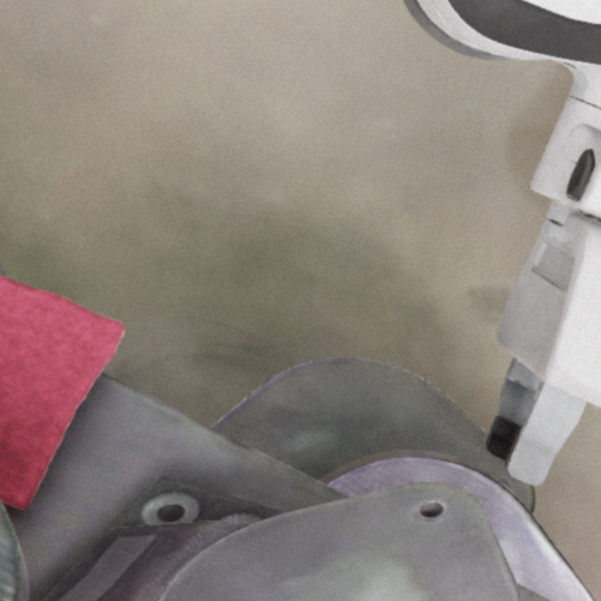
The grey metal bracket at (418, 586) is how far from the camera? Approx. 1.52 m.
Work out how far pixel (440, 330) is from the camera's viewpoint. Approx. 2.19 m.
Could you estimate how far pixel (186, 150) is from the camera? Approx. 2.25 m.
